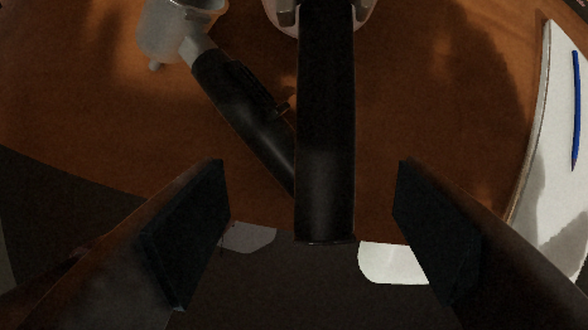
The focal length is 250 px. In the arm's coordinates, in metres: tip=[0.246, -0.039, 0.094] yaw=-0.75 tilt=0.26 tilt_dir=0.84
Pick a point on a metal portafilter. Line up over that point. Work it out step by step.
Metal portafilter: at (241, 98)
Going straight down, the gripper lands at: (310, 183)
Gap right in the picture: about -0.040 m
Gap up in the picture: about 0.041 m
Picture right, in the arm's axes = (cos(yaw), sin(yaw)) = (cos(-0.75), sin(-0.75)) = (0.732, -0.682)
Picture up, in the arm's axes = (-sin(yaw), cos(yaw)) = (0.682, 0.732)
Move = gap right * picture right + gap up * picture up = -0.040 * (0.732, -0.682) + 0.041 * (0.682, 0.732) = (-0.001, 0.057) m
New position = tip + move = (0.246, -0.039) + (-0.001, 0.057) = (0.245, 0.018) m
Distance to move = sqrt((-0.001)^2 + 0.057^2) = 0.057 m
Lined up before the move (within 0.02 m)? 0.057 >= 0.02, so no
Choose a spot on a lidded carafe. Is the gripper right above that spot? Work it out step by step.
Lidded carafe: at (323, 27)
Going straight down, the gripper lands at: (310, 183)
Gap right in the picture: about 0.005 m
Gap up in the picture: about 0.061 m
Picture right, in the arm's axes = (cos(yaw), sin(yaw)) = (cos(-0.75), sin(-0.75)) = (0.732, -0.682)
Picture up, in the arm's axes = (-sin(yaw), cos(yaw)) = (0.682, 0.732)
Move = gap right * picture right + gap up * picture up = 0.005 * (0.732, -0.682) + 0.061 * (0.682, 0.732) = (0.045, 0.041) m
New position = tip + move = (0.246, -0.039) + (0.045, 0.041) = (0.291, 0.002) m
Distance to move = sqrt(0.045^2 + 0.041^2) = 0.061 m
Lined up (within 0.02 m)? 0.061 >= 0.02, so no
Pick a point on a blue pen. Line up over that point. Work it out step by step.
Blue pen: at (576, 132)
Going straight down, the gripper lands at: (310, 183)
Gap right in the picture: about 0.286 m
Gap up in the picture: about 0.036 m
Picture right, in the arm's axes = (cos(yaw), sin(yaw)) = (cos(-0.75), sin(-0.75)) = (0.732, -0.682)
Picture up, in the arm's axes = (-sin(yaw), cos(yaw)) = (0.682, 0.732)
Move = gap right * picture right + gap up * picture up = 0.286 * (0.732, -0.682) + 0.036 * (0.682, 0.732) = (0.234, -0.169) m
New position = tip + move = (0.246, -0.039) + (0.234, -0.169) = (0.480, -0.208) m
Distance to move = sqrt(0.234^2 + (-0.169)^2) = 0.289 m
Lined up before the move (within 0.02 m)? 0.289 >= 0.02, so no
